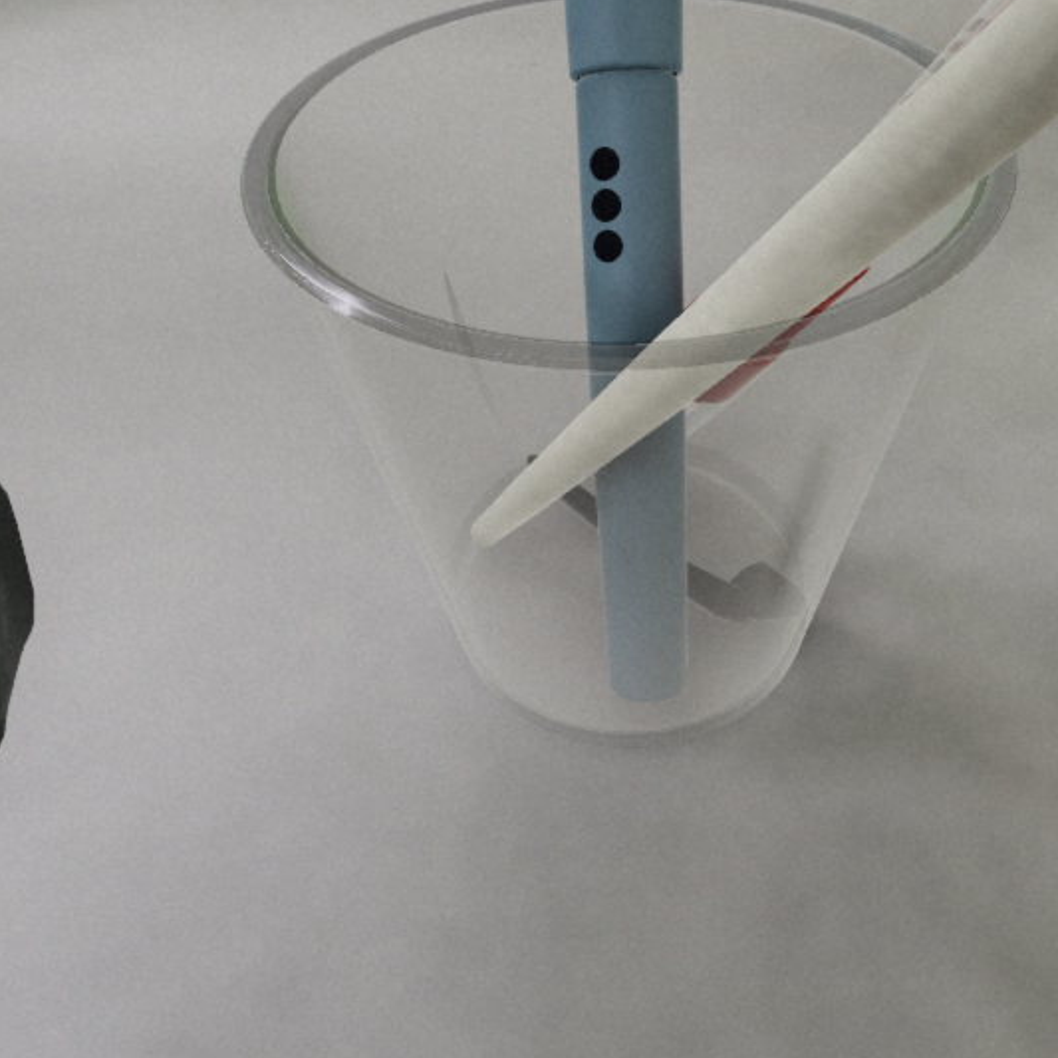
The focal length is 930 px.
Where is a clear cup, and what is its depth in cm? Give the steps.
Location: (679, 582)
Opposite edges: (240, 182), (871, 484)
Apparent size = √((871 − 240)² + (484 − 182)²) = 700 px
Real size ≈ 6.5 cm
Depth = focal length × real size ÷ apparent size = 930 × 6.5 ÷ 700 = 8.6 cm
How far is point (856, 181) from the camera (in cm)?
6.5
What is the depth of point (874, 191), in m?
0.064
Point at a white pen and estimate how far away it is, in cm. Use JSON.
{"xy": [951, 135], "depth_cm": 5.8}
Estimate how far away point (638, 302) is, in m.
0.109
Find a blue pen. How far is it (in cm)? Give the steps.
Location: (640, 264)
Opposite edges: (580, 206), (680, 202)
Apparent size = √((680 − 580)² + (206 − 202)²) = 100 px
Real size ≈ 1.2 cm
Depth = focal length × real size ÷ apparent size = 930 × 1.2 ÷ 100 = 11.2 cm
